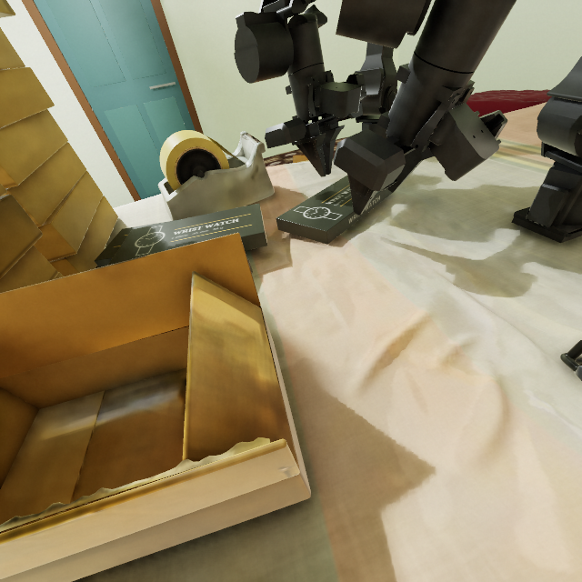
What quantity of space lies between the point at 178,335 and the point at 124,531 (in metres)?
0.118

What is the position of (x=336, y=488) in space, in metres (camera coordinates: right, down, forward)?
(0.029, 0.123, 0.161)

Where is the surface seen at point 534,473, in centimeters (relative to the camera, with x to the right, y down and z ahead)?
(12.7, 9.5, 13.5)

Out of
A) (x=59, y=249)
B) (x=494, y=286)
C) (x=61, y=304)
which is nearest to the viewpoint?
(x=61, y=304)

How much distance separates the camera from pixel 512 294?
9.12 inches

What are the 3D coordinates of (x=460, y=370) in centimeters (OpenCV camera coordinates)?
(12.4, 5.8, 18.9)

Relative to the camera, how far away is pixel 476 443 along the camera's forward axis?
0.154 metres

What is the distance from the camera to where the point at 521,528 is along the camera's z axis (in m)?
0.121

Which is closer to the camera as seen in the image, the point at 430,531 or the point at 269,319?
the point at 430,531

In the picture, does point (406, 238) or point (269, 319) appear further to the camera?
point (406, 238)

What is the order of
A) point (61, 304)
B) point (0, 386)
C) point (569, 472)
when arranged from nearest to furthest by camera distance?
point (569, 472)
point (61, 304)
point (0, 386)

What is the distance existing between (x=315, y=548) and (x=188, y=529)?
0.069 m

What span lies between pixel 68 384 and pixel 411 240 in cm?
38.7

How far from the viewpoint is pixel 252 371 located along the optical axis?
5.61 inches

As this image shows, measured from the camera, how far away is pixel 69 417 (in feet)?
0.670

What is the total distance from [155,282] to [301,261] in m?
0.191

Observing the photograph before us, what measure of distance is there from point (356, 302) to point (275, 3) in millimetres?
403

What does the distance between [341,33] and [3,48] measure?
0.425 metres

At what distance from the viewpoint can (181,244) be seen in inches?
13.02

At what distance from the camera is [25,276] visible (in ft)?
0.723

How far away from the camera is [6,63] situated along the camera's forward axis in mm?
320

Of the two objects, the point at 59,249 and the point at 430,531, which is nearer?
the point at 430,531

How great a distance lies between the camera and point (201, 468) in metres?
0.070
